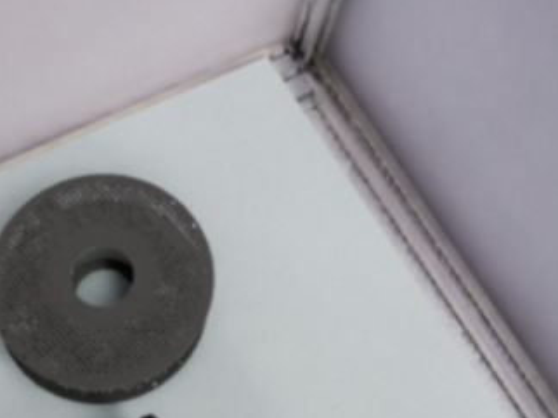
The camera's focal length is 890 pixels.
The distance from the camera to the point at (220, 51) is 38 in.
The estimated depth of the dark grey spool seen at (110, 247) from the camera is 32 in.
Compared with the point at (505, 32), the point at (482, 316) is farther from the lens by 9 in.
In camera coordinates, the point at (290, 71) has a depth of 40 in.
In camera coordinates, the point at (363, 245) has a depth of 36 in.
